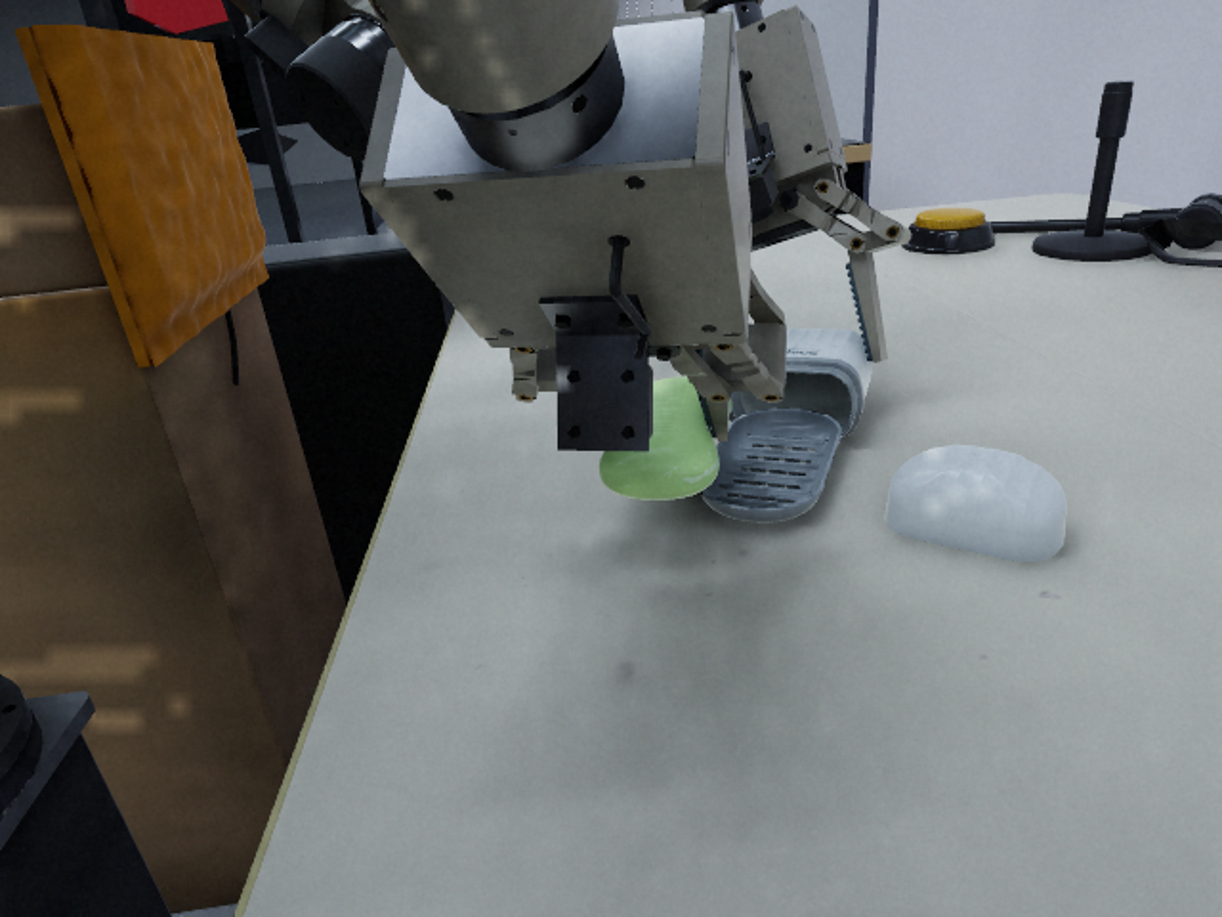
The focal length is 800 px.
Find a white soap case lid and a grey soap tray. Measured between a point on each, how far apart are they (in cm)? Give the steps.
White soap case lid: pixel (1007, 490), depth ≈ 30.3 cm
Grey soap tray: pixel (793, 428), depth ≈ 41.8 cm
Offset in the image plane ≈ 6.1 cm
Depth offset = 41.8 − 30.3 = 11.5 cm
Total distance = √(offset in the image plane² + depth offset²) = √(6.1² + 11.5²) = 13.0 cm
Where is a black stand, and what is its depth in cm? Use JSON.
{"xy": [1060, 243], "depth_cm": 71.8}
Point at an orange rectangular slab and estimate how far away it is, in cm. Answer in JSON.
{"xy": [157, 94], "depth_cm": 65.2}
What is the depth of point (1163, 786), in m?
0.21
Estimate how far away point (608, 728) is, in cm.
24.7
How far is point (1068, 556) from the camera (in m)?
0.31
